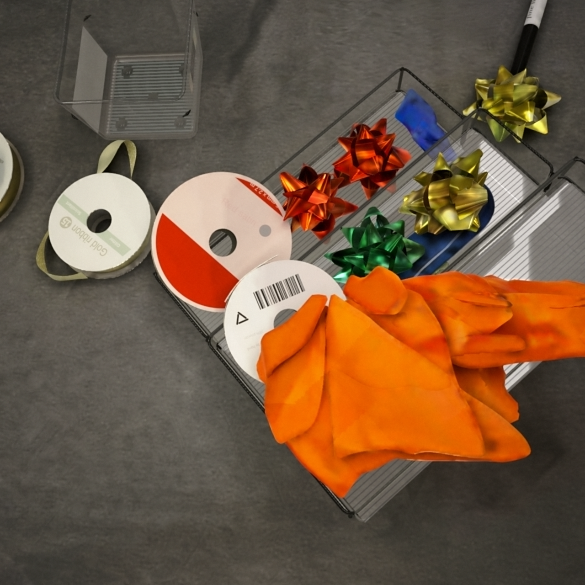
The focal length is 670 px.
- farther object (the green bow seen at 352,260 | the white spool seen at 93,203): white spool
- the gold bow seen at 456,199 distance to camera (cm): 44
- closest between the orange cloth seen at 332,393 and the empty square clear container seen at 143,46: orange cloth
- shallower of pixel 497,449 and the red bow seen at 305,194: pixel 497,449
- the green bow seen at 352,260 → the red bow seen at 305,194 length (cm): 8
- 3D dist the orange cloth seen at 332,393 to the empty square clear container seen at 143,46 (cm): 37
